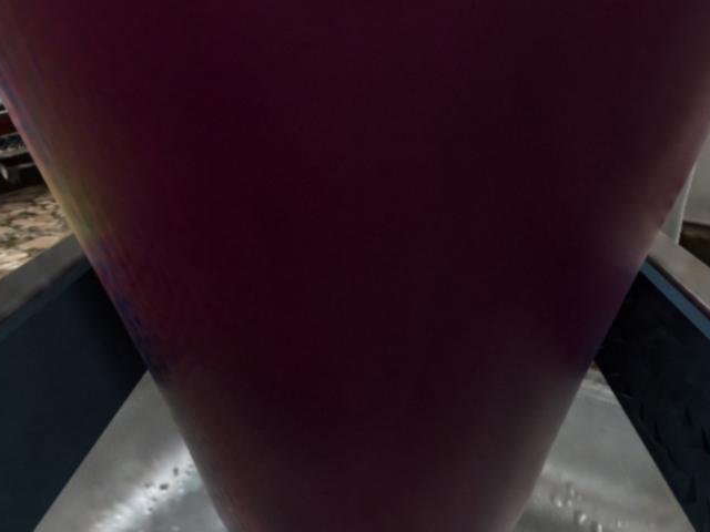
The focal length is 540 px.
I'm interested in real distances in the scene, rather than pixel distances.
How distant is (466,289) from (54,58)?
0.032 m

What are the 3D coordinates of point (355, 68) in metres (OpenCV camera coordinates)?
(0.000, -0.011, 0.030)

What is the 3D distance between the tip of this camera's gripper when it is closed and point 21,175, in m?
0.511

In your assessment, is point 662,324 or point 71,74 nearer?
point 71,74

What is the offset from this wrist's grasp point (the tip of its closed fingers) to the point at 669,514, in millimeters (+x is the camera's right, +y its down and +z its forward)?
(198, 162, 241)

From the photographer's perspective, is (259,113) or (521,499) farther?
(521,499)

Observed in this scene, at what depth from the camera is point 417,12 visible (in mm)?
28

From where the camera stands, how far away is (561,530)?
0.350 m

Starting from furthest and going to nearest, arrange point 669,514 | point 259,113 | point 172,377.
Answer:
1. point 669,514
2. point 172,377
3. point 259,113

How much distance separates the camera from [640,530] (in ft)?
1.115

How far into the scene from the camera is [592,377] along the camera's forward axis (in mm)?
329

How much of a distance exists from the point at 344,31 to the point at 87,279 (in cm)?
4.9

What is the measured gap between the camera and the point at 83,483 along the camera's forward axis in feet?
1.073

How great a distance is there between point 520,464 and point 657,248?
3.3cm

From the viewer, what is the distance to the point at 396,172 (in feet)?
0.111

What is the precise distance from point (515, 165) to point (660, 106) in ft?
0.038

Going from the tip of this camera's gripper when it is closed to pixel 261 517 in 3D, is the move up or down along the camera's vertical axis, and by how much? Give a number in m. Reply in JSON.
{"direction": "down", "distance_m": 0.033}

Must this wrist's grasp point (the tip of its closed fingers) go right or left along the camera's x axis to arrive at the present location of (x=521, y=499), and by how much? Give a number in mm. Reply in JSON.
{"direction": "right", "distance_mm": 19}

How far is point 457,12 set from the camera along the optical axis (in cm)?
2.8

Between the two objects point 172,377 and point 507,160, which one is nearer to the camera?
point 507,160

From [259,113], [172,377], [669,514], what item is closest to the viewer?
[259,113]

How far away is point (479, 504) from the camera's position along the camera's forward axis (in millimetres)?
63

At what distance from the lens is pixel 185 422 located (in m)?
0.063

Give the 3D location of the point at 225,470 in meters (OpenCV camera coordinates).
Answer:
(-0.015, 0.024, 0.063)

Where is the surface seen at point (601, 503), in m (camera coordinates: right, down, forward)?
(0.164, 0.159, 0.352)

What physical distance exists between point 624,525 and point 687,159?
0.379 m
